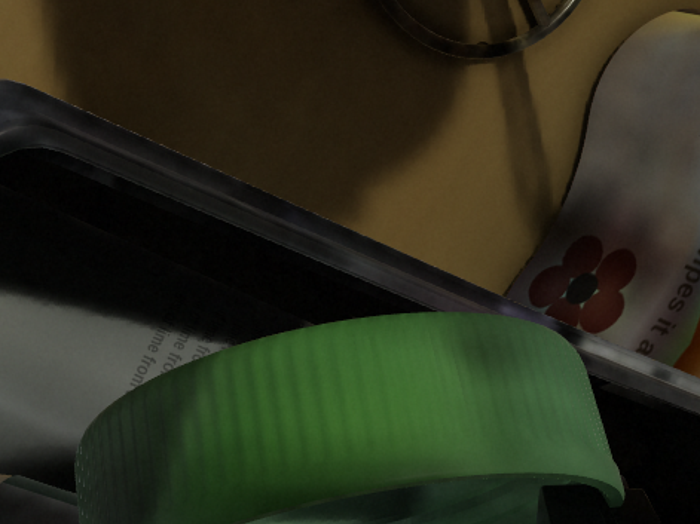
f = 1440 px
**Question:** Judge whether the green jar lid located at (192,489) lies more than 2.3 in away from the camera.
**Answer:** yes

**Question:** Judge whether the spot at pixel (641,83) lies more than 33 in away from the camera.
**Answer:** no

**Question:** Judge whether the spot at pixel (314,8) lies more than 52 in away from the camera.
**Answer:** no

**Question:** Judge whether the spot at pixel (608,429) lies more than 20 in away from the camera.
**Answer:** no

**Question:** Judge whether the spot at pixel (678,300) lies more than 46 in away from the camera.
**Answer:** no

